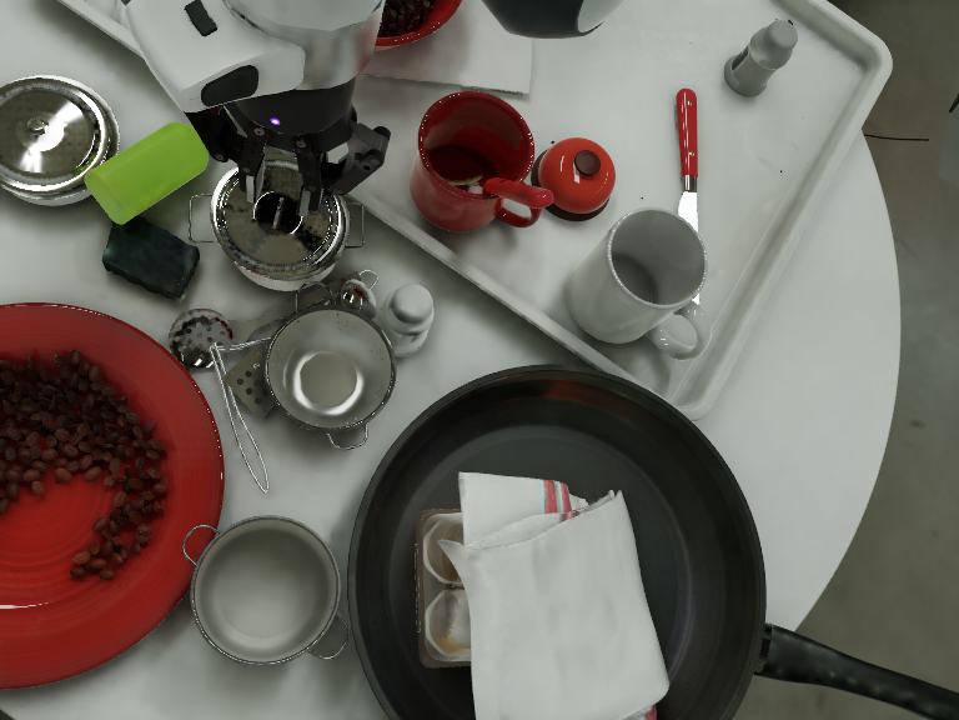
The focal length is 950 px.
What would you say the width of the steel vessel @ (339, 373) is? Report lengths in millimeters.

Side to side, the width of the steel vessel @ (339, 373) is about 96mm.

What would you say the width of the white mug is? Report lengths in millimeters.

Side to side, the width of the white mug is about 99mm.

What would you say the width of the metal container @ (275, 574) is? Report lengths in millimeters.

Side to side, the width of the metal container @ (275, 574) is about 95mm.

